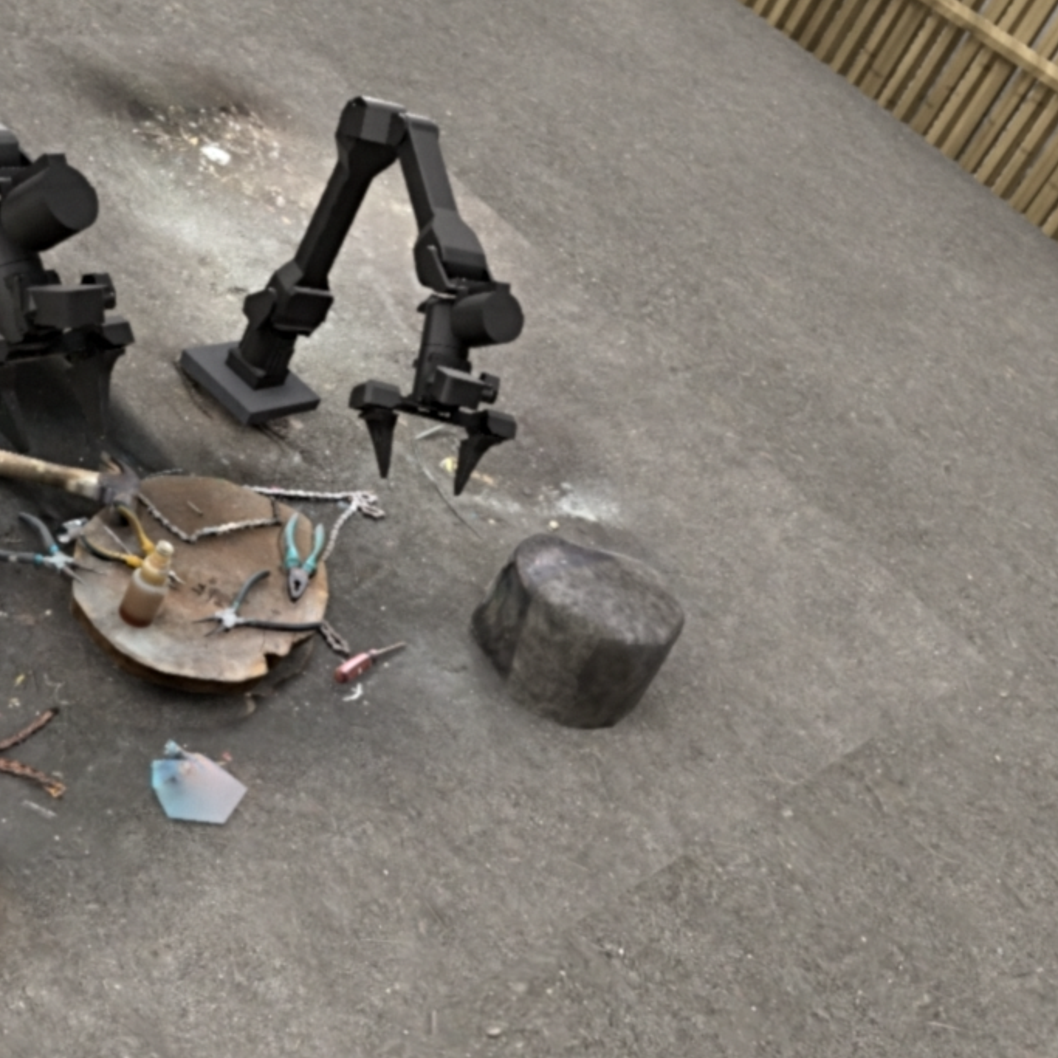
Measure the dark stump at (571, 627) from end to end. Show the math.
True size ≈ 23.3 cm
Edge pixels: (492, 578), (653, 679)
Apparent size = √((653 − 492)² + (679 − 578)²) = 190 px
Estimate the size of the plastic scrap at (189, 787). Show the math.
True size ≈ 9.6 cm
Edge pixels: (153, 762), (229, 816)
Apparent size = √((229 − 153)² + (816 − 762)²) = 93 px
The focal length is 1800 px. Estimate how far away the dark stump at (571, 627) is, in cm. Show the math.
Depth = focal length × true size ÷ apparent size = 1800 × 23.3 ÷ 190 = 220.7 cm
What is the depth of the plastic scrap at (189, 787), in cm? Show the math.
Depth = focal length × true size ÷ apparent size = 1800 × 9.6 ÷ 93 = 185.8 cm
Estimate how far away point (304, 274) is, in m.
2.269
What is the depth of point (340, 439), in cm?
242.3
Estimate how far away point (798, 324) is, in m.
3.402
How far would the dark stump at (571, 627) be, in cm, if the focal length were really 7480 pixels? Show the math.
Depth = focal length × true size ÷ apparent size = 7480 × 23.3 ÷ 190 = 917.3 cm
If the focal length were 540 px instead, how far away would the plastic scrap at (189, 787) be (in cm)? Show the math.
Depth = focal length × true size ÷ apparent size = 540 × 9.6 ÷ 93 = 55.7 cm
